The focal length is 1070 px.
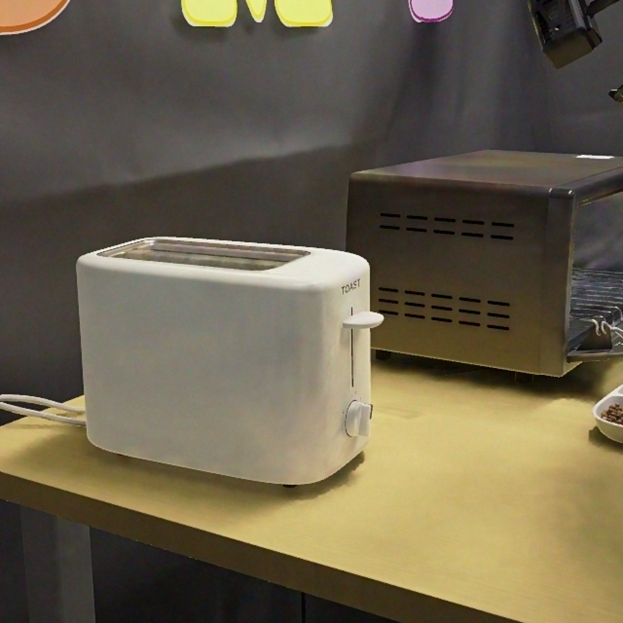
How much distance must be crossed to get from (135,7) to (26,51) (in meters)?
0.192

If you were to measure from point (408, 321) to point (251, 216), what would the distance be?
375 mm

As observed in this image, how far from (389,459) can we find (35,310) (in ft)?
1.336

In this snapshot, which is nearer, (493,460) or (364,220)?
(493,460)

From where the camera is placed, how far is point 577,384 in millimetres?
1057

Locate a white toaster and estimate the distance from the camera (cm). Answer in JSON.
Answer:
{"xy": [263, 382], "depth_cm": 77.7}

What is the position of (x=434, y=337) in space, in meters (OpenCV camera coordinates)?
(0.123, 0.026, 1.067)

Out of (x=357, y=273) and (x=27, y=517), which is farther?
(x=27, y=517)

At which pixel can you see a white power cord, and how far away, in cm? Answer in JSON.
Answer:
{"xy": [67, 420], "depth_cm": 94.9}

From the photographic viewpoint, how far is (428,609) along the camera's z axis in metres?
0.654

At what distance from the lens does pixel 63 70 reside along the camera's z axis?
1088 millimetres

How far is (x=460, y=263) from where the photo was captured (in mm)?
1031

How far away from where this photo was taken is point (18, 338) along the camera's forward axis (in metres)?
1.045

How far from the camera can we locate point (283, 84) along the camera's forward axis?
1.455 metres

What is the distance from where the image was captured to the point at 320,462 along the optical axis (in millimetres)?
794

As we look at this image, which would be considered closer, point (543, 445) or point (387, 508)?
point (387, 508)

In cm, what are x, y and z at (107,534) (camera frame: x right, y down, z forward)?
(-23.6, 25.9, 123.4)

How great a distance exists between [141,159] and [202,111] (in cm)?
14.2

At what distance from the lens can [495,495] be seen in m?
0.795
